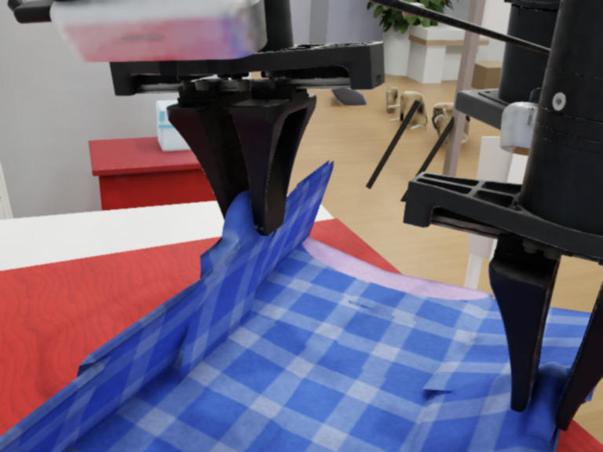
**Question:** In this picture, how far from the camera is the red box lid at pixel (106, 163) in cm? Round it.
**Answer:** 134

**Question:** point (21, 160) further from lens than point (405, 378)
True or false?
**Answer:** True.

**Question:** What's the distance from my viewpoint to point (549, 445) in cm? Round it.
**Answer:** 26

**Question:** Point (534, 298) — depth in cm? Round it.
**Answer:** 23

